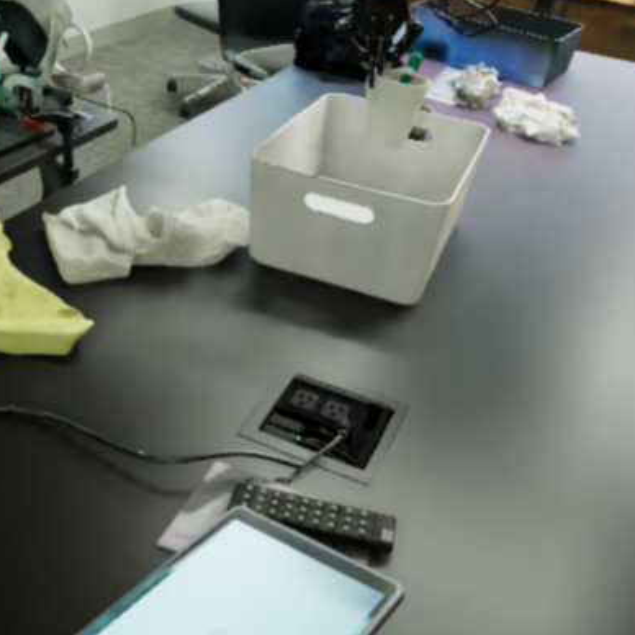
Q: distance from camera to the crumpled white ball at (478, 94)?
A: 1.99 metres from the camera.
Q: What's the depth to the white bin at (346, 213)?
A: The depth is 1.39 metres.
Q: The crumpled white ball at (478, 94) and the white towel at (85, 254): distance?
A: 1.21 metres
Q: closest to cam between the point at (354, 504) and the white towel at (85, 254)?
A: It looks like the point at (354, 504) is nearer.
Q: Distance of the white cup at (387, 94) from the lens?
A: Close to 1.23 metres.
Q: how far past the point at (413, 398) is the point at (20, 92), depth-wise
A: My estimate is 0.40 metres.
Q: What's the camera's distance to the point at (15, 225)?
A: About 1.22 metres.
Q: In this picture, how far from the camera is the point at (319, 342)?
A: Approximately 1.06 metres.
